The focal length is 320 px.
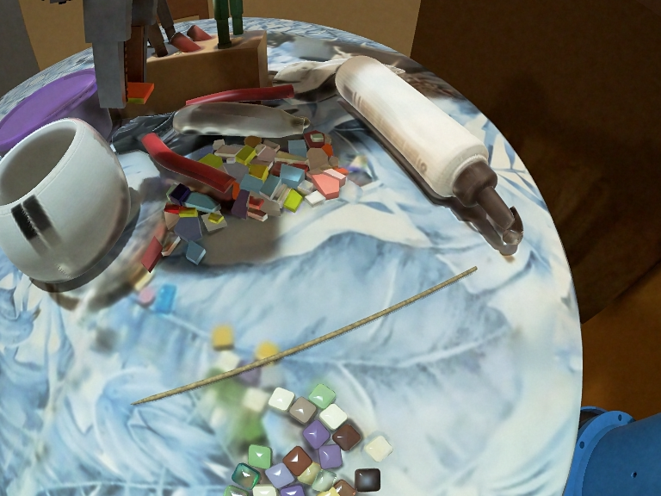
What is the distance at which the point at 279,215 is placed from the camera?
8.60 inches

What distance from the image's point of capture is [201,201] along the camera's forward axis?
8.54 inches

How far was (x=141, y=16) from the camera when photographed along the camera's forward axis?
11.9 cm

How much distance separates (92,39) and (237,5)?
233 mm

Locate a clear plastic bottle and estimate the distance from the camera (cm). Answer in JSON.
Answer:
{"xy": [243, 114], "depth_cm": 25.1}

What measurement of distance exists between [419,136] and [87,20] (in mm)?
228

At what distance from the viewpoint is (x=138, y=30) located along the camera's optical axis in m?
0.122

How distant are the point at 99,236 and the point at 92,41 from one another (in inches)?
4.78

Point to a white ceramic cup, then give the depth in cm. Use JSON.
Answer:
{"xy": [49, 226], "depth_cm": 13.4}

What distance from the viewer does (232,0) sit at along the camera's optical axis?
0.257 m

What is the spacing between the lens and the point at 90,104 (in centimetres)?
22.6

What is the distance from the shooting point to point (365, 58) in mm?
280

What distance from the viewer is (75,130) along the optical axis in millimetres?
161

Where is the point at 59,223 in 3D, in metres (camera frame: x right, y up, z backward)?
(-0.160, 0.015, -0.138)

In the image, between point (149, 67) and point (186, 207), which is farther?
point (149, 67)

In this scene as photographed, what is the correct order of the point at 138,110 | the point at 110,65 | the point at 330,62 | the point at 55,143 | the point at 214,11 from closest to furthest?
1. the point at 110,65
2. the point at 55,143
3. the point at 214,11
4. the point at 138,110
5. the point at 330,62

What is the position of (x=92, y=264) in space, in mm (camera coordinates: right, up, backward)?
(-164, -12, -175)

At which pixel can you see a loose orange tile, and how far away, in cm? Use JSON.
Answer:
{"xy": [144, 89], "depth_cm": 14.3}

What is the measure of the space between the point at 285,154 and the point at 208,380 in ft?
0.595

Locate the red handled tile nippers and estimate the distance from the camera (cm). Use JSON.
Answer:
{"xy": [138, 129], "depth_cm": 25.6}

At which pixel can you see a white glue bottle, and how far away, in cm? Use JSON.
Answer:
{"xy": [406, 124], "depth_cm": 23.6}

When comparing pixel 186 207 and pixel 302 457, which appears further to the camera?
pixel 186 207
